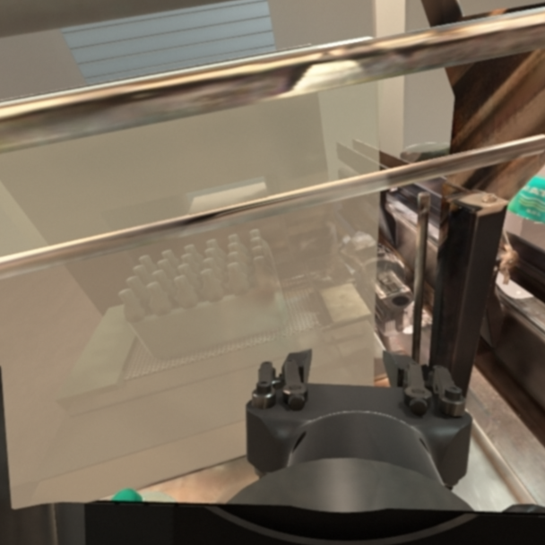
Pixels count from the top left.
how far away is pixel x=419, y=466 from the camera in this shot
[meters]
0.064 m.
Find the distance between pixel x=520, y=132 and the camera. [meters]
0.284 m.
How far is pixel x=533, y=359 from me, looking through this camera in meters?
0.459 m.
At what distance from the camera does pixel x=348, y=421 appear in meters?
0.082 m.
